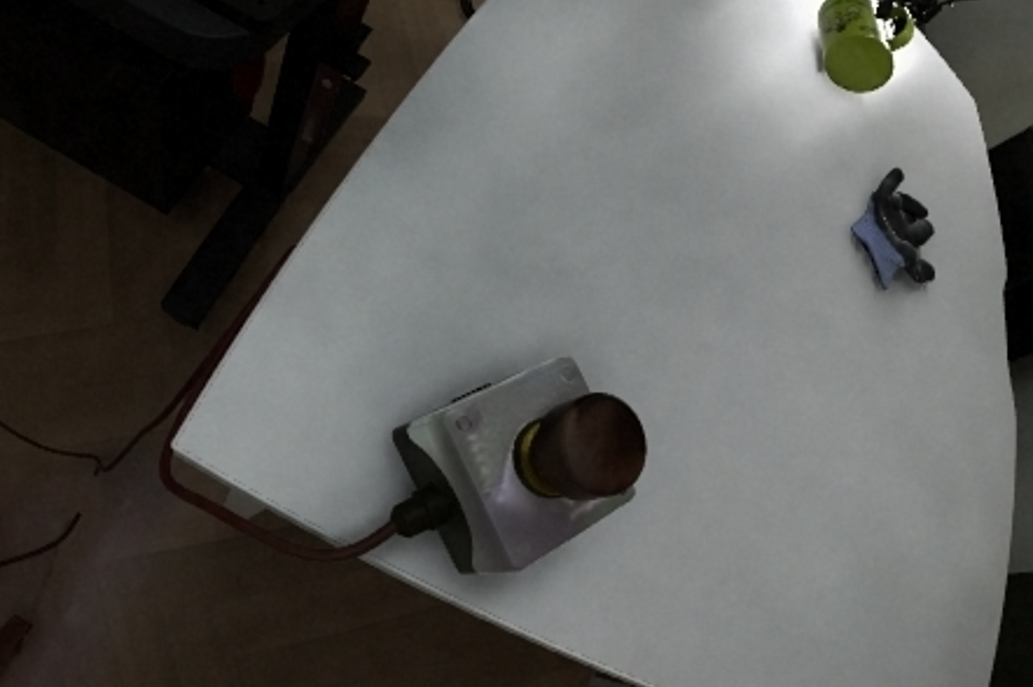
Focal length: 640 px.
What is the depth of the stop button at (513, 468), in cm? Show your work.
True span: about 7.5 cm
Edge pixels: (476, 390), (553, 550)
Apparent span = sqrt((553 - 476)^2 + (550 - 390)^2) = 178 px
Distance = focal length * true span / apparent span = 640 * 7.5 / 178 = 27.0 cm
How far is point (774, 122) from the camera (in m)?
0.51
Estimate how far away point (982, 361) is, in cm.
58.7
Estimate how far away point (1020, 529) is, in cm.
75.0
